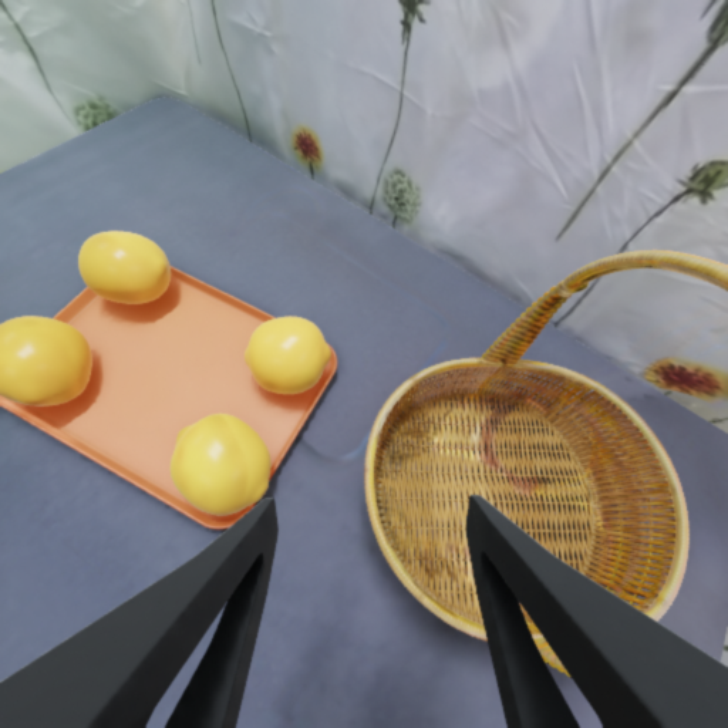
**Question:** Could you tell me how far apart the wicker basket seen at (508, 351) and the yellow citrus fruit seen at (286, 344) really are? [inches]
**Answer:** roughly 7.8 inches

**Question:** How much distance separates the camera from the point at (205, 566)? [inches]
**Answer:** Depth: 2.8 inches.

**Question:** Based on this photo, what's the distance between the point at (268, 354) and the point at (603, 532)? [inches]
**Answer:** Straight line: 14.1 inches.

